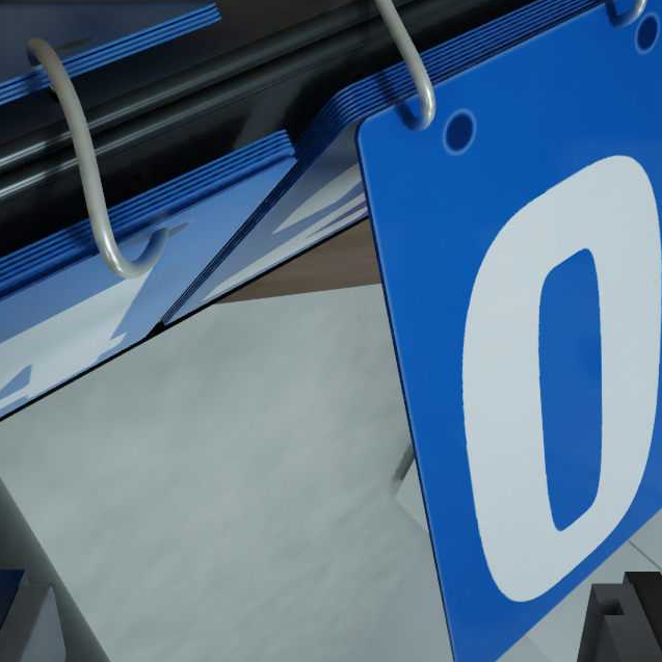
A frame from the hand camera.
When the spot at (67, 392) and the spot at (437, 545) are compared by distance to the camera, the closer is the spot at (437, 545).
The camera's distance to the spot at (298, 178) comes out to 13.0 centimetres.
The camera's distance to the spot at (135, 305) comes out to 15.8 centimetres.
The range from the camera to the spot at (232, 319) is 159.4 centimetres.
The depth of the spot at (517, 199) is 13.6 centimetres.
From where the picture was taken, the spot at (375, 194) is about 11.7 centimetres away.
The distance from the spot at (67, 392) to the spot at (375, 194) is 139.0 centimetres.
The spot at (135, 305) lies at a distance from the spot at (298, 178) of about 4.7 centimetres.
